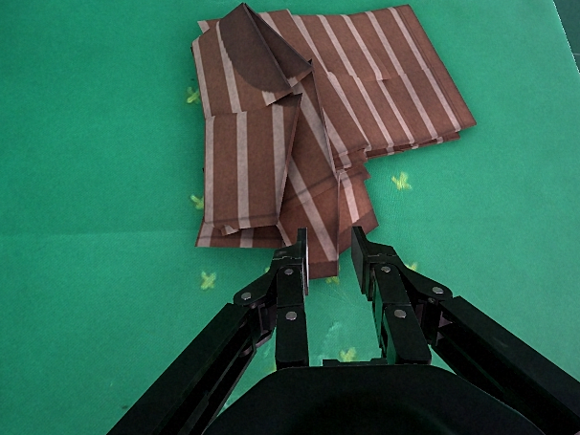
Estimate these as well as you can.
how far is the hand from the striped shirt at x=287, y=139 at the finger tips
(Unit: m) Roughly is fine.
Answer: 0.07 m
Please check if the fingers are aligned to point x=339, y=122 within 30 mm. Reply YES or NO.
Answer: NO
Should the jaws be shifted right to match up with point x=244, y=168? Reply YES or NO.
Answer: NO
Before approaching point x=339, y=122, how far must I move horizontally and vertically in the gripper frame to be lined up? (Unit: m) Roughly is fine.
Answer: Right: 0.01 m and up: 0.07 m
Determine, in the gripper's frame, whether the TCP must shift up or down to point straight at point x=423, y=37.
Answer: Up
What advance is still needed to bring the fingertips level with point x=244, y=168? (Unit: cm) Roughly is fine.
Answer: 2 cm
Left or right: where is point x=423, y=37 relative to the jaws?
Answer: Right
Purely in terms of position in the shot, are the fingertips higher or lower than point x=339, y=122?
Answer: Lower
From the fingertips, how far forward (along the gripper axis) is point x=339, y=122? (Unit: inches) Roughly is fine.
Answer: 2 in
